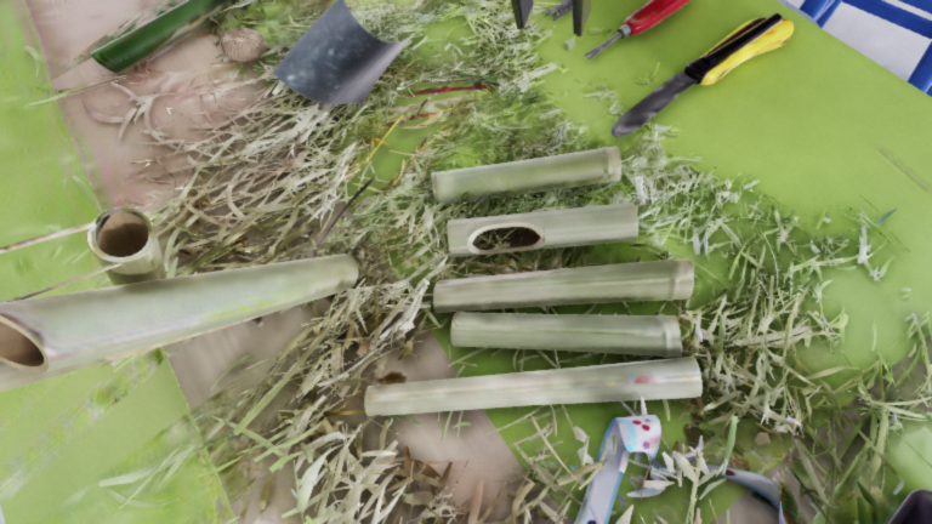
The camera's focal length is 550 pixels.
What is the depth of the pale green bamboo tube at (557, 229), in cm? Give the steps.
True size ≈ 16.9 cm
Endpoints: (448, 240), (638, 221)
Size in pixels = √((638 - 448)² + (240 - 221)²) = 191 px
Depth = focal length · true size / size in pixels = 550 · 16.9 / 191 = 48.7 cm
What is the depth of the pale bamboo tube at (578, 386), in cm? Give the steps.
True size ≈ 26.7 cm
Endpoints: (364, 406), (701, 376)
Size in pixels = √((701 - 364)² + (406 - 376)²) = 338 px
Depth = focal length · true size / size in pixels = 550 · 26.7 / 338 = 43.4 cm
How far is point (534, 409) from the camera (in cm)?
45.7
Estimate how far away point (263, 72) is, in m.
0.671
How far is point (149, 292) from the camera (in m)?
0.340
